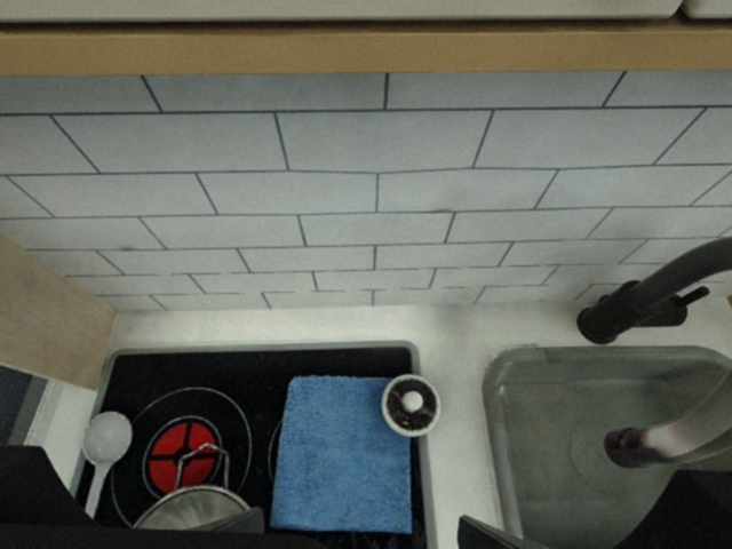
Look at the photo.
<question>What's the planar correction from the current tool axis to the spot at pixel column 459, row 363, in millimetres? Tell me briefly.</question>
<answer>Move 82 millimetres right and 48 millimetres down.</answer>
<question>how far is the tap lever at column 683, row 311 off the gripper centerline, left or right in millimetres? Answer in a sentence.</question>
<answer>To be in line with the tap lever at column 683, row 311, the fingertips should slide 261 millimetres right.</answer>
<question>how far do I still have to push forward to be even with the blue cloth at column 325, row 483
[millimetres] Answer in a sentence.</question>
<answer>The axial distance from the jaws to the blue cloth at column 325, row 483 is 118 millimetres.</answer>
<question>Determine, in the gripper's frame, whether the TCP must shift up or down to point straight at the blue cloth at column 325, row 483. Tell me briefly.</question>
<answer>Shift down.</answer>
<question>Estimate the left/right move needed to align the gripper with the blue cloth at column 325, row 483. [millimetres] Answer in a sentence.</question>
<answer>Compared with the fingertips, the blue cloth at column 325, row 483 sits off to the side by 31 millimetres left.</answer>
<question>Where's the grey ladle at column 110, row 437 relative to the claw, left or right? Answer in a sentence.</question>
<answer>Compared with the jaws, the grey ladle at column 110, row 437 is off to the left.</answer>
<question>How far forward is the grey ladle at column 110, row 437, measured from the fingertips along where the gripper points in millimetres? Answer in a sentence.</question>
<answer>Counting only the direction the gripper points, the grey ladle at column 110, row 437 is ahead of the jaw tips by 140 millimetres.</answer>
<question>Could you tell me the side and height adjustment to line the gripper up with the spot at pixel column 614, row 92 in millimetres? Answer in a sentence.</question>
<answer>The alignment correction needed for the spot at pixel column 614, row 92 in the gripper's frame is 109 millimetres right and 157 millimetres up.</answer>
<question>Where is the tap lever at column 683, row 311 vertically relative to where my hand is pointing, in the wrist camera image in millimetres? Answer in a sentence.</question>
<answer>The up/down move of the end effector in its own frame that lines it up with the tap lever at column 683, row 311 is 8 millimetres up.</answer>
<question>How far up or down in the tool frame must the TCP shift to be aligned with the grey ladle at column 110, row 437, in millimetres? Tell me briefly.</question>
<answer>It's 86 millimetres down in the gripper's frame.</answer>
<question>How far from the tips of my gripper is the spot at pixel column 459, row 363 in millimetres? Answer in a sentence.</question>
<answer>From the end effector fingertips to the spot at pixel column 459, row 363 it is 219 millimetres.</answer>
